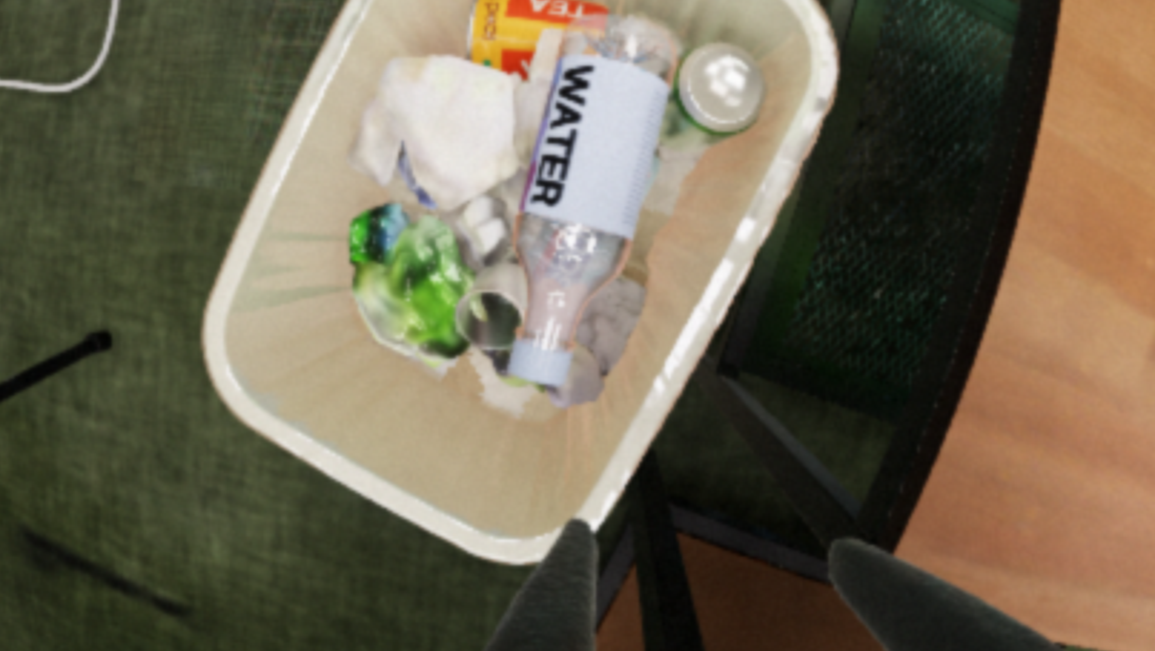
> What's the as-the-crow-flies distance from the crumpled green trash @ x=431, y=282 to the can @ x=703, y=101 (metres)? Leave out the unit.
0.188
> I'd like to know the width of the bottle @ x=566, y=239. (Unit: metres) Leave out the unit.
0.061
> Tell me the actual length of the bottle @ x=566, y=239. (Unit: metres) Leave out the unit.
0.176
